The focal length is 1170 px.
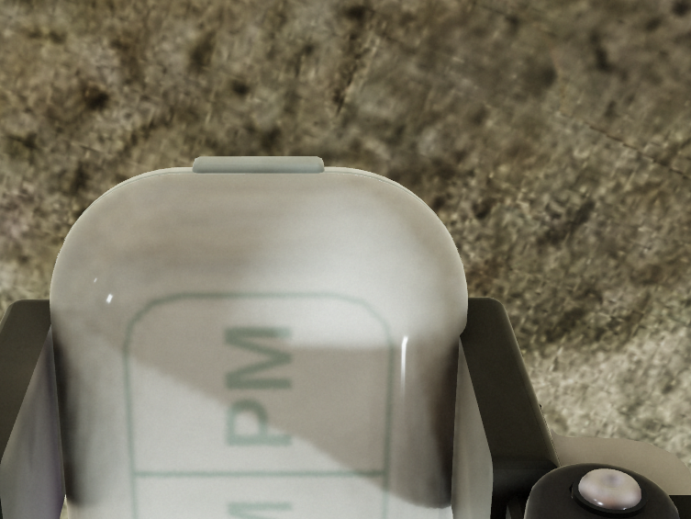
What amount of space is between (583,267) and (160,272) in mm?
164

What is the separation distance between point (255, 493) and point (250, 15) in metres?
0.133

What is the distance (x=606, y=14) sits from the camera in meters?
0.241

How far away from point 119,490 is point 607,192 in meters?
0.160

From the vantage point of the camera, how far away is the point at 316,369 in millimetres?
120

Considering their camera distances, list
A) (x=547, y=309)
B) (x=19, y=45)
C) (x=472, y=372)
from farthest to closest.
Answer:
(x=547, y=309)
(x=19, y=45)
(x=472, y=372)

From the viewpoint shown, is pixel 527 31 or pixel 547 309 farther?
pixel 547 309

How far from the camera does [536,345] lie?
0.271 meters

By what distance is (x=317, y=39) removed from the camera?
9.39 inches

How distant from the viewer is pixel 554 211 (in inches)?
10.15

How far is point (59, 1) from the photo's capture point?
232 mm

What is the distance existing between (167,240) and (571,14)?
147 millimetres

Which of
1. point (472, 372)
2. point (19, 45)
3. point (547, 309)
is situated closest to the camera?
point (472, 372)

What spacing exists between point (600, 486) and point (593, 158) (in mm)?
169

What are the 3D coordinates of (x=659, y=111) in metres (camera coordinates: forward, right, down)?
(0.250, 0.066, -0.031)

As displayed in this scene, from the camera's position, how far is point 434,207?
25.5 centimetres

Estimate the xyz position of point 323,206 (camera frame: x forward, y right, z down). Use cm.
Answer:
(11.8, -0.2, -0.5)

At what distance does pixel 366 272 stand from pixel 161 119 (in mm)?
136

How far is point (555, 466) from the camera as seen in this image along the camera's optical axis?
10.3 cm

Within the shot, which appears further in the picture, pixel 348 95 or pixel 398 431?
pixel 348 95

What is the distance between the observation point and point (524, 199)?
25.6 centimetres

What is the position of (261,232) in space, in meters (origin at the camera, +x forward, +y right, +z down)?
(0.117, -0.008, -0.003)
